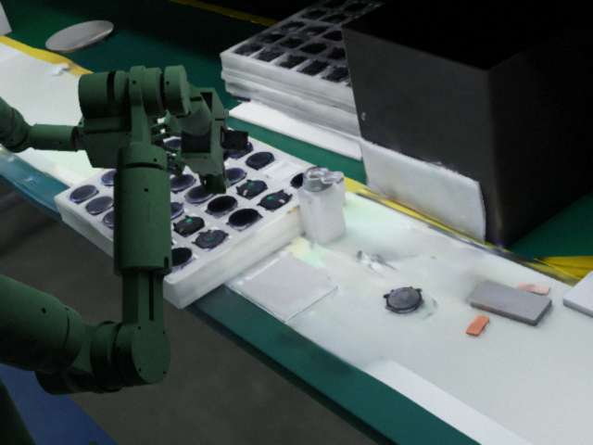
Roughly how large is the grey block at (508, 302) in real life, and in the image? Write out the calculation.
Actual span ≈ 10.2 cm
Endpoints: (474, 292), (545, 313)
Span in the image = √((545 - 474)² + (313 - 292)²) = 74 px
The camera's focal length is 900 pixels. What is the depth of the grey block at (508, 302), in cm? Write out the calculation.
Depth = focal length · actual span / span in the image = 900 · 10.2 / 74 = 124.1 cm
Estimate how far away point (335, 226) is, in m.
1.428
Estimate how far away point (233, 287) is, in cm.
138.2
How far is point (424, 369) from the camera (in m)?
1.160
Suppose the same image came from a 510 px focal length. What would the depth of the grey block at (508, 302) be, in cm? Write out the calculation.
Depth = focal length · actual span / span in the image = 510 · 10.2 / 74 = 70.3 cm
